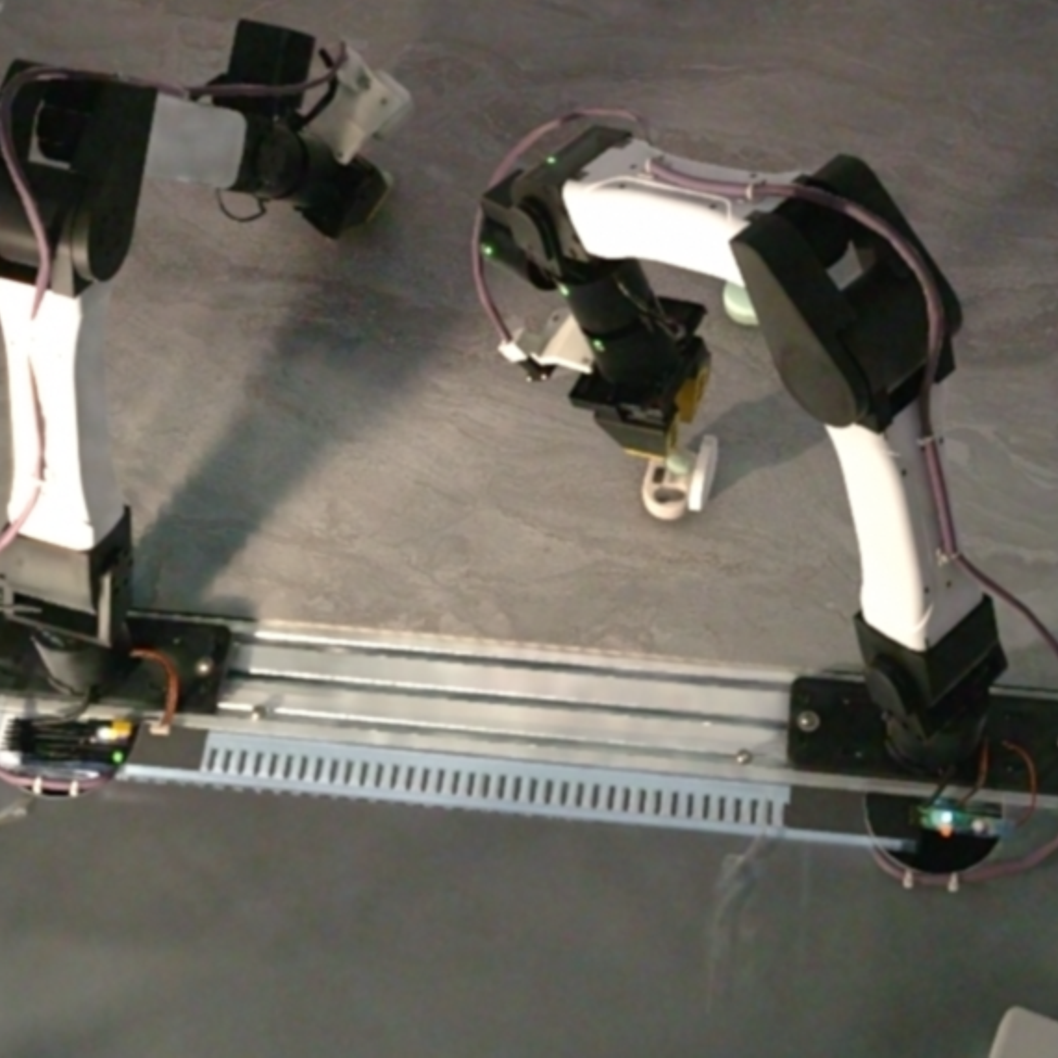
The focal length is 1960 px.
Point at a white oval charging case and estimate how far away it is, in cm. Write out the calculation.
Position in the image: (673, 497)
Edge pixels: (643, 497), (714, 467)
Apparent size = sqrt((714 - 643)^2 + (497 - 467)^2) = 77 px
Actual size: about 6.1 cm
Distance = focal length * actual size / apparent size = 1960 * 6.1 / 77 = 155.3 cm
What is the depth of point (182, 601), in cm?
146.5
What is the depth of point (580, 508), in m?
1.49
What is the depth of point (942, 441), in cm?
115.5
